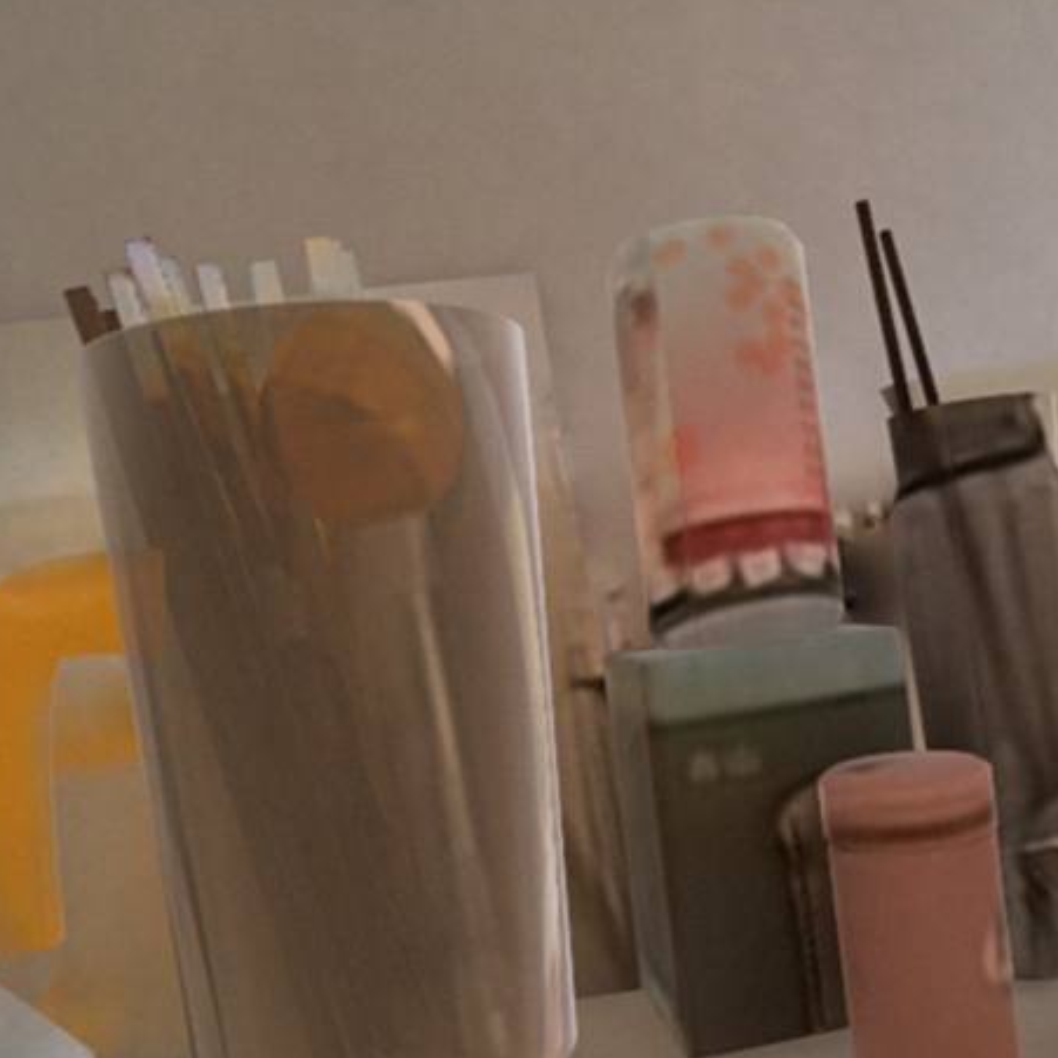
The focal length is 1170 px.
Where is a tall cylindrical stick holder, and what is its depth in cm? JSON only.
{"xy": [1028, 597], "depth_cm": 35.9}
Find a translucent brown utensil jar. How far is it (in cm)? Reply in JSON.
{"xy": [392, 984], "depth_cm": 28.8}
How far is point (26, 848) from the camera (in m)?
0.31
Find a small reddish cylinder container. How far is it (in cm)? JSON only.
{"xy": [925, 1012], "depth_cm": 28.2}
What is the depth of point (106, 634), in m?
0.31
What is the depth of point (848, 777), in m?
0.29
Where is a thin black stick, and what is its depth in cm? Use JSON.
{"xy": [885, 303], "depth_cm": 38.1}
